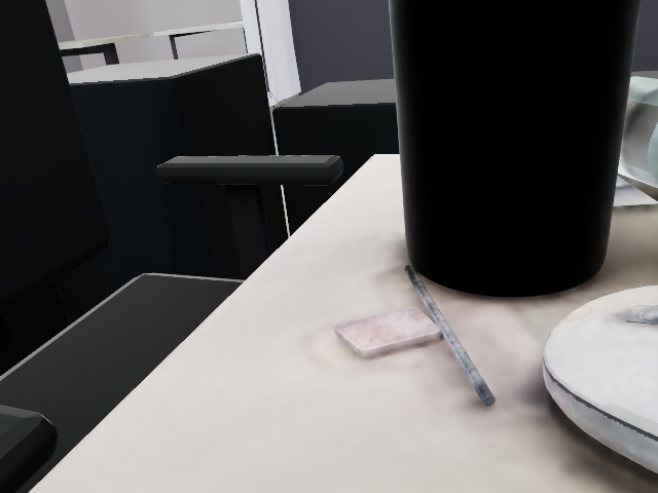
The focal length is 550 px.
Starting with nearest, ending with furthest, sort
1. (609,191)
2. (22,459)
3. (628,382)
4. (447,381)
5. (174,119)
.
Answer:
(628,382), (447,381), (609,191), (22,459), (174,119)

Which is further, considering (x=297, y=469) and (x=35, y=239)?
(x=35, y=239)

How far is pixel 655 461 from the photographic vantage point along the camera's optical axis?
93 mm

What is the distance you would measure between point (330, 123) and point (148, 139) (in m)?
0.44

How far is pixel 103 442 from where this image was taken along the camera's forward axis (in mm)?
120

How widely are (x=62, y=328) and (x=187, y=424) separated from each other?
4.918 ft

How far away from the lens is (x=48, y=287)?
4.608 feet

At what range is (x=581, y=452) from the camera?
104mm

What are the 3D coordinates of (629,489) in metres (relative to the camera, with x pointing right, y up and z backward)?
(0.052, -0.042, -0.096)

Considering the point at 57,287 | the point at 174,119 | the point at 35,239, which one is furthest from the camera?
the point at 57,287

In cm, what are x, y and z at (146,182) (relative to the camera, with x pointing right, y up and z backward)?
(-38.2, 13.5, -115.5)

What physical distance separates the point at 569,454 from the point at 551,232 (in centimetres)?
6.2

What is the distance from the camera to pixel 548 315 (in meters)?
0.15

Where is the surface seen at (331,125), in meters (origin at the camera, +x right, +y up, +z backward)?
(0.006, 0.293, -1.337)

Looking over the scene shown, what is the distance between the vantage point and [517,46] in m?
0.13

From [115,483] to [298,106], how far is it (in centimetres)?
131.2

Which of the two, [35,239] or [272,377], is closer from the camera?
[272,377]

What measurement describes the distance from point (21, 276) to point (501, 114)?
2.255ft

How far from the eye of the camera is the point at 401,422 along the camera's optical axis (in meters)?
0.12

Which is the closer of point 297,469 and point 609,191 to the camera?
point 297,469

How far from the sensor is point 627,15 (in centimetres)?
13.0

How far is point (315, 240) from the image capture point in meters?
0.21

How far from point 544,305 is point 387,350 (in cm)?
4.8
